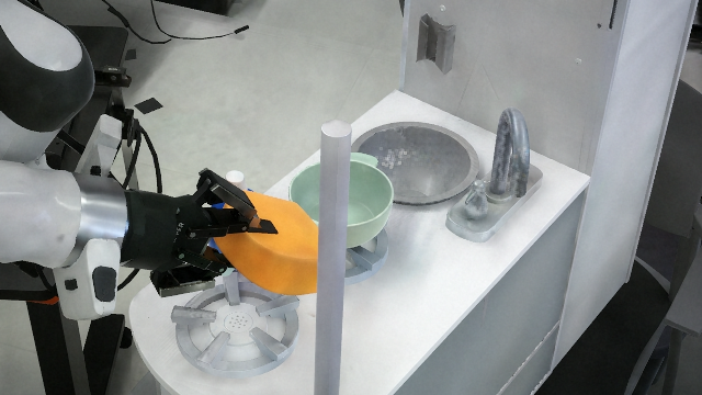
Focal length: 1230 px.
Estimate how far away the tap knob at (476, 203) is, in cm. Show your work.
Real size ≈ 4.9 cm
Edge pixels: (476, 179), (476, 219)
Size in the image = 219 − 179 = 40 px
Distance from the camera = focal length × real size ÷ size in the image = 1230 × 4.9 ÷ 40 = 150.7 cm
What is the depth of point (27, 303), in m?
1.921
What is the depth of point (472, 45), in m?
1.553
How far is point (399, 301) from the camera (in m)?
1.363
